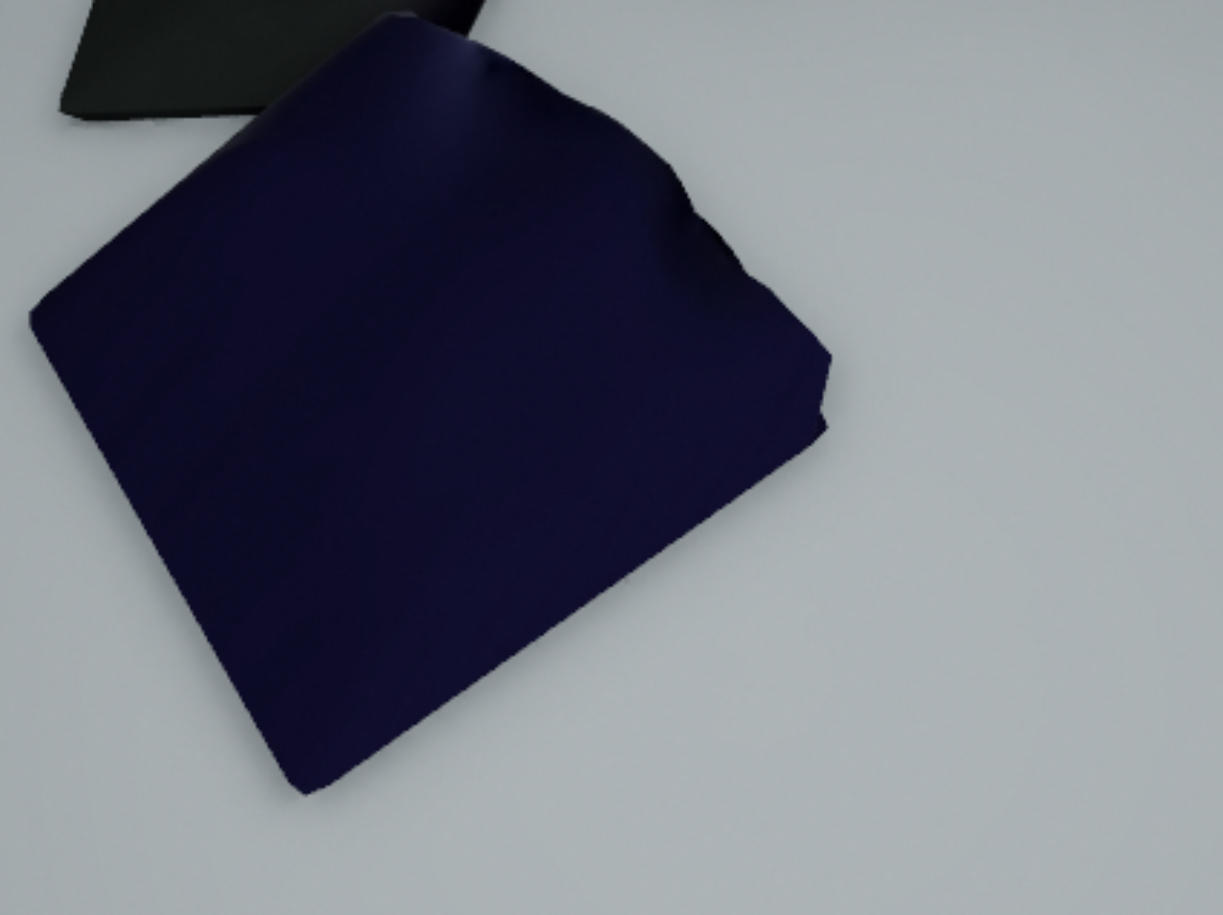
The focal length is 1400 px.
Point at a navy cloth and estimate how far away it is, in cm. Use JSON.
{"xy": [499, 294], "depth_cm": 36.7}
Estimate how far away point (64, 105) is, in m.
0.432
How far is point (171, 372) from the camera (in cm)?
38.0
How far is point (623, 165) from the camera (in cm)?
38.4
